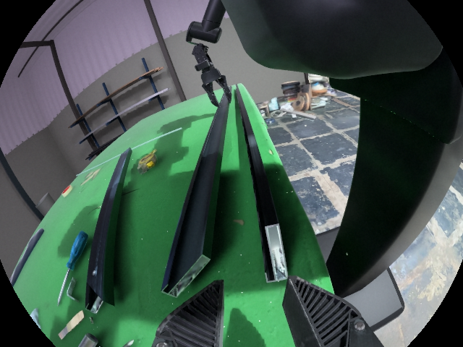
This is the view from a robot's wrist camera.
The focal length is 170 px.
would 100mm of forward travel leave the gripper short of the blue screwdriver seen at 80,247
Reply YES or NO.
YES
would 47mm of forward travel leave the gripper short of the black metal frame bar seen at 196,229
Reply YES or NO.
YES
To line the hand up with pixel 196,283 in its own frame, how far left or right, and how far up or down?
5.4cm to the left, 6.6cm down.
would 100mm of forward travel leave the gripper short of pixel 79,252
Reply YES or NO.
YES
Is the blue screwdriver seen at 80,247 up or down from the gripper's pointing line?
Down.
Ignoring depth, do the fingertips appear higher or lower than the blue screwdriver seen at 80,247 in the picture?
Lower.
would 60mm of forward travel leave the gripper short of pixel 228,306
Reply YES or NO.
NO
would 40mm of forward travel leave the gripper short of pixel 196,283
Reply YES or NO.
YES
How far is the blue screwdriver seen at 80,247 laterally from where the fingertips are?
33.4cm to the left.
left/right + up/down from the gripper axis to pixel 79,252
33.4cm to the left, 11.2cm down.
